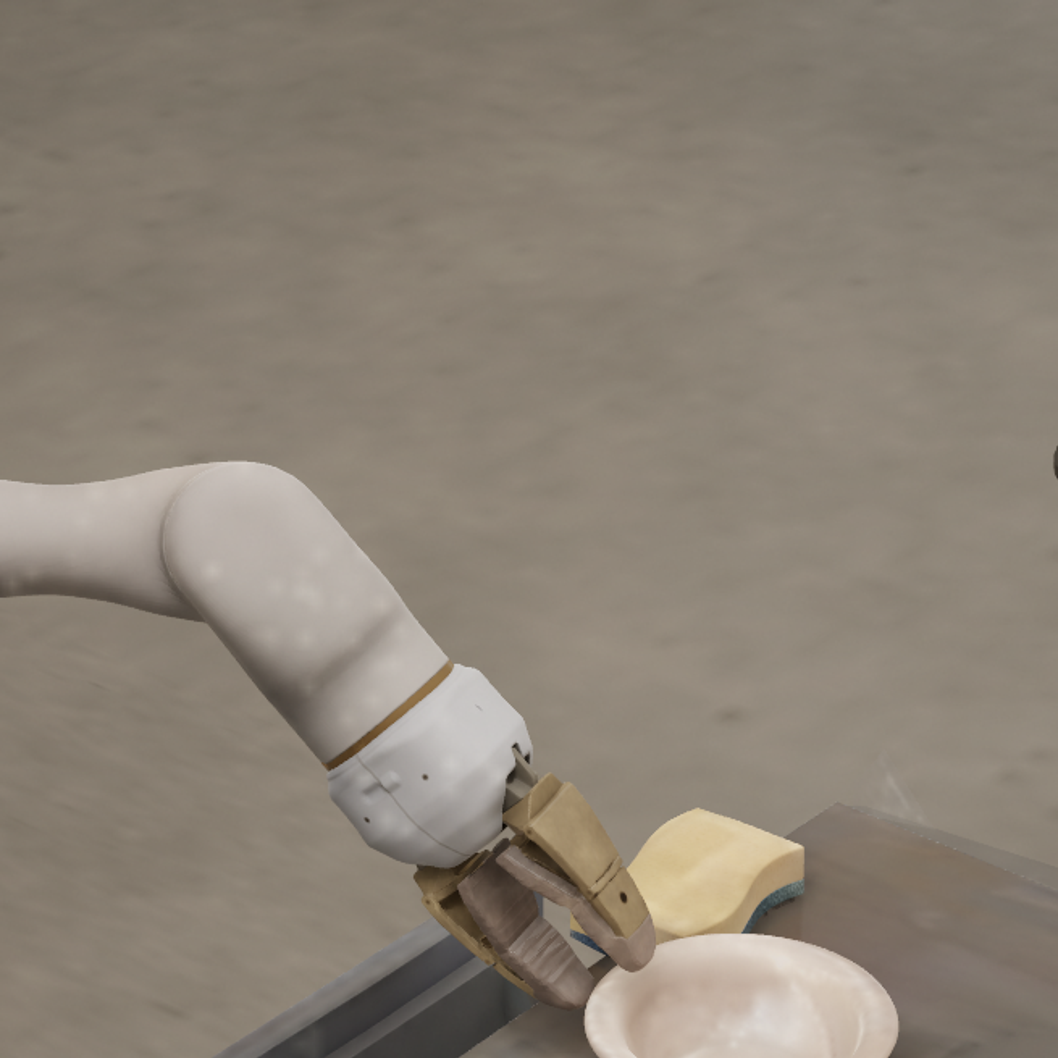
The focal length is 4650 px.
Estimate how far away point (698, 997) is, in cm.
229.7
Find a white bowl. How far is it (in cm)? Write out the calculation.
Position in the image: (734, 1032)
Edges: (586, 1034), (897, 1034)
Span in the image = 897 - 586 = 311 px
Real span ≈ 14.9 cm
Distance = focal length · real span / span in the image = 4650 · 14.9 / 311 = 222.8 cm
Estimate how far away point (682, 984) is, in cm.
229.2
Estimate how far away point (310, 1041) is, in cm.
253.2
